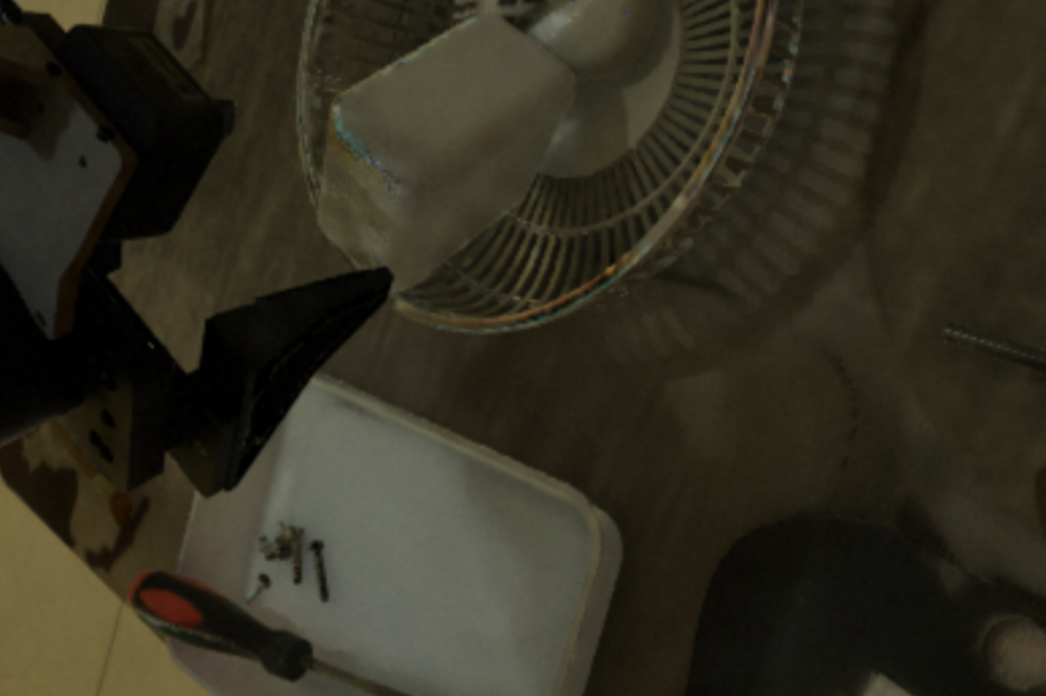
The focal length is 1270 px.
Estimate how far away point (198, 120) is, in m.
0.306
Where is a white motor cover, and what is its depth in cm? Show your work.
Location: (389, 200)
Edge pixels: (324, 234), (548, 51)
Apparent size = √((548 − 324)² + (234 − 51)²) = 289 px
Real size ≈ 10.5 cm
Depth = focal length × real size ÷ apparent size = 1270 × 10.5 ÷ 289 = 46.1 cm
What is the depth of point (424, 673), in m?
0.506
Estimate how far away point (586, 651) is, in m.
0.437
